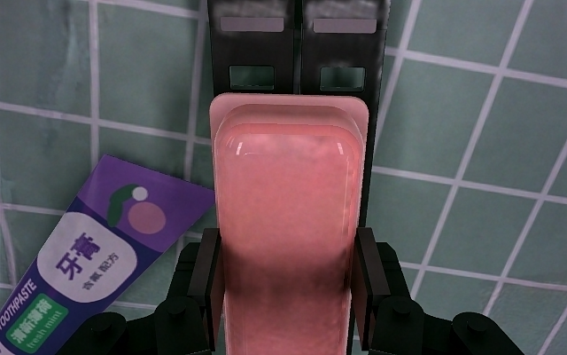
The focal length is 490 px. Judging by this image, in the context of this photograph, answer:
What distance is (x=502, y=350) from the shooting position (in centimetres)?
12.0

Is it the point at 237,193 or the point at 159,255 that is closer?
the point at 237,193

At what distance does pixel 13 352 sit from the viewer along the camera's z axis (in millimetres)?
224

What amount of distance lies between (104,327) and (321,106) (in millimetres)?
88

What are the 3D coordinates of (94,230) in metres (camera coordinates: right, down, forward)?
(-0.082, 0.023, 0.213)

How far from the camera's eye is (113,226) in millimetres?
214

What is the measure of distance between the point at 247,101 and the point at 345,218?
4.8 centimetres

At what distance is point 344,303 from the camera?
17.4 centimetres

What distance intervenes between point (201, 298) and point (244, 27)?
0.292 feet

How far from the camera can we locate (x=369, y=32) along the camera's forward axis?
0.166 m

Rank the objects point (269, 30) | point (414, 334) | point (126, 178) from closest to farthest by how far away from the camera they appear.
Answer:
point (414, 334) → point (269, 30) → point (126, 178)

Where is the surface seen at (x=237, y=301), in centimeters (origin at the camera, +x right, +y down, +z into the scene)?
(-1.6, 4.3, 17.1)

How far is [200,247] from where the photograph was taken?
15.9cm

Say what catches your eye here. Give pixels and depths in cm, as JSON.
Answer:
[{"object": "pink rounded block", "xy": [299, 157], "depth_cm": 14.4}]

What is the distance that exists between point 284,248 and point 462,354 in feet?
0.200

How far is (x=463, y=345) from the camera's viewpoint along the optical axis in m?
0.122

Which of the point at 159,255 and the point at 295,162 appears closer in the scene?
the point at 295,162

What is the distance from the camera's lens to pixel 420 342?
123mm
